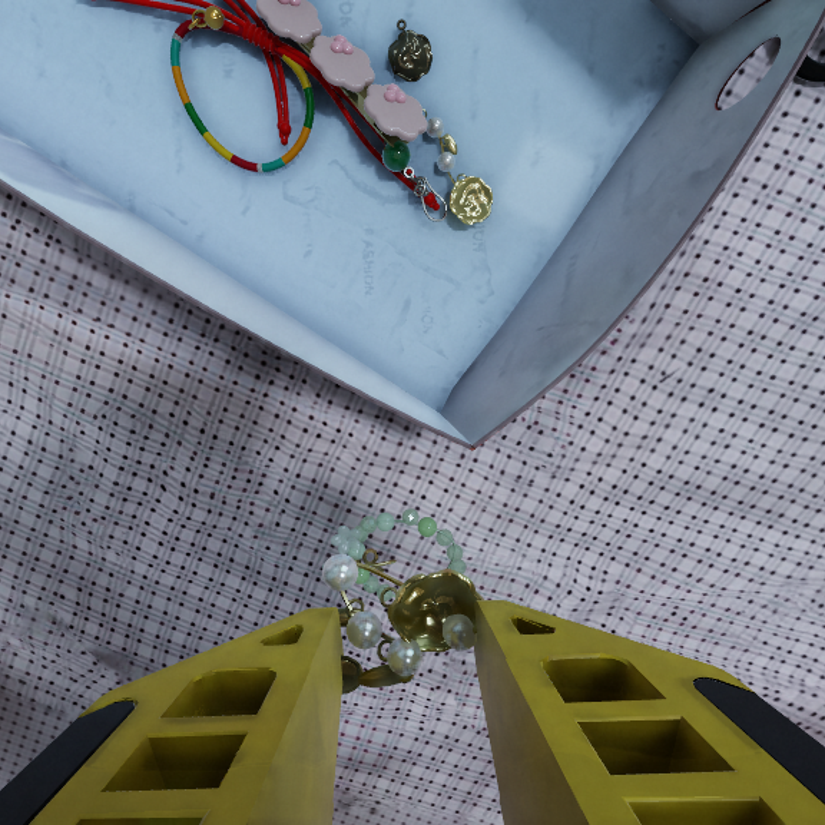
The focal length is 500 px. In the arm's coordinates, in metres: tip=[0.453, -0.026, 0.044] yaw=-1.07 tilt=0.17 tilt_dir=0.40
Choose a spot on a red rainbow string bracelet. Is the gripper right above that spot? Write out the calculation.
Red rainbow string bracelet: pixel (294, 56)
Going straight down, the gripper lands at: (393, 435)
Offset right in the picture: about -0.025 m
Offset up in the picture: about 0.137 m
Picture right, in the arm's axes = (cos(yaw), sin(yaw)) = (cos(-1.07), sin(-1.07)) = (0.480, -0.877)
Picture up, in the arm's axes = (-sin(yaw), cos(yaw)) = (0.877, 0.480)
Move = offset right * picture right + offset up * picture up = -0.025 * (0.480, -0.877) + 0.137 * (0.877, 0.480) = (0.108, 0.088) m
New position = tip + move = (0.453, -0.026) + (0.108, 0.088) = (0.561, 0.062) m
Length of the move = sqrt(0.108^2 + 0.088^2) = 0.139 m
Lined up (within 0.02 m)? 0.139 >= 0.02, so no
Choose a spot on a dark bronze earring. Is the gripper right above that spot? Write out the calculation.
Dark bronze earring: pixel (411, 53)
Going straight down, the gripper lands at: (393, 435)
Offset right in the picture: about 0.014 m
Offset up in the picture: about 0.137 m
Picture right, in the arm's axes = (cos(yaw), sin(yaw)) = (cos(-1.07), sin(-1.07)) = (0.480, -0.877)
Picture up, in the arm's axes = (-sin(yaw), cos(yaw)) = (0.877, 0.480)
Move = offset right * picture right + offset up * picture up = 0.014 * (0.480, -0.877) + 0.137 * (0.877, 0.480) = (0.127, 0.053) m
New position = tip + move = (0.453, -0.026) + (0.127, 0.053) = (0.580, 0.027) m
Length of the move = sqrt(0.127^2 + 0.053^2) = 0.138 m
Lined up (within 0.02 m)? 0.138 >= 0.02, so no
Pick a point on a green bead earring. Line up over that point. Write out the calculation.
Green bead earring: pixel (390, 155)
Going straight down, the gripper lands at: (393, 435)
Offset right in the picture: about 0.004 m
Offset up in the picture: about 0.104 m
Picture right, in the arm's axes = (cos(yaw), sin(yaw)) = (cos(-1.07), sin(-1.07)) = (0.480, -0.877)
Picture up, in the arm's axes = (-sin(yaw), cos(yaw)) = (0.877, 0.480)
Move = offset right * picture right + offset up * picture up = 0.004 * (0.480, -0.877) + 0.104 * (0.877, 0.480) = (0.093, 0.046) m
New position = tip + move = (0.453, -0.026) + (0.093, 0.046) = (0.546, 0.020) m
Length of the move = sqrt(0.093^2 + 0.046^2) = 0.104 m
Lined up before the move (within 0.02 m)? 0.104 >= 0.02, so no
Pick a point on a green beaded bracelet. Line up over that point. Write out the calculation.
Green beaded bracelet: pixel (355, 549)
Going straight down, the gripper lands at: (393, 435)
Offset right in the picture: about -0.018 m
Offset up in the picture: about -0.046 m
Picture right, in the arm's axes = (cos(yaw), sin(yaw)) = (cos(-1.07), sin(-1.07)) = (0.480, -0.877)
Picture up, in the arm's axes = (-sin(yaw), cos(yaw)) = (0.877, 0.480)
Move = offset right * picture right + offset up * picture up = -0.018 * (0.480, -0.877) + (-0.046) * (0.877, 0.480) = (-0.049, -0.006) m
New position = tip + move = (0.453, -0.026) + (-0.049, -0.006) = (0.404, -0.032) m
Length of the move = sqrt((-0.049)^2 + (-0.006)^2) = 0.049 m
Lined up before the move (within 0.02 m)? 0.049 >= 0.02, so no
